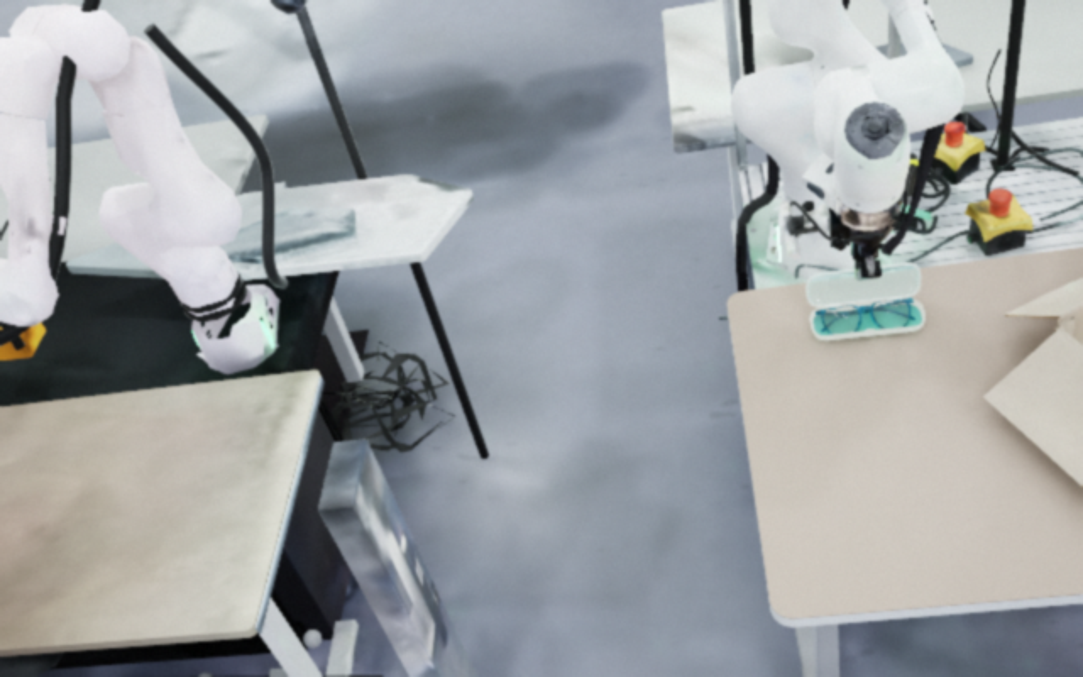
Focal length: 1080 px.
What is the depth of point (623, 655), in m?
2.308
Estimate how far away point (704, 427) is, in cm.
271.9
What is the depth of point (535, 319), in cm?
313.8
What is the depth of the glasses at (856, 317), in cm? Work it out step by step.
Real size ≈ 12.7 cm
Edges: (822, 321), (910, 312)
Size in pixels = √((910 − 822)² + (321 − 312)²) = 88 px
Depth = focal length × real size ÷ size in pixels = 1080 × 12.7 ÷ 88 = 155.9 cm
